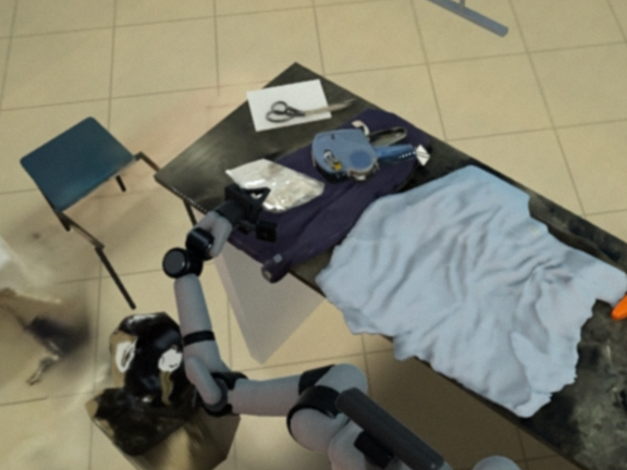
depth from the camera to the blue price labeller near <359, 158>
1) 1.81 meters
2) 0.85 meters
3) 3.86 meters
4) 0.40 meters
1) 1.81 meters
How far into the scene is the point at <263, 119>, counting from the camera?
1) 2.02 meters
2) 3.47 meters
1) 2.02 meters
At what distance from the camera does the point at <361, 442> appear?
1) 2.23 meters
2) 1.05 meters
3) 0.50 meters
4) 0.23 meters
2) 1.05 meters
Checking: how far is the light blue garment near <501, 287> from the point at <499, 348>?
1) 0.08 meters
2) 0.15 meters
2) 0.15 meters
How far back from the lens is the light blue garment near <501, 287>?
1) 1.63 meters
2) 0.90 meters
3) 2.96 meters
1) 1.63 meters
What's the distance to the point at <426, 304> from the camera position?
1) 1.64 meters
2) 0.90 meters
1) 1.64 meters
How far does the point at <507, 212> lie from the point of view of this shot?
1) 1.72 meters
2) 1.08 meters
1) 1.72 meters
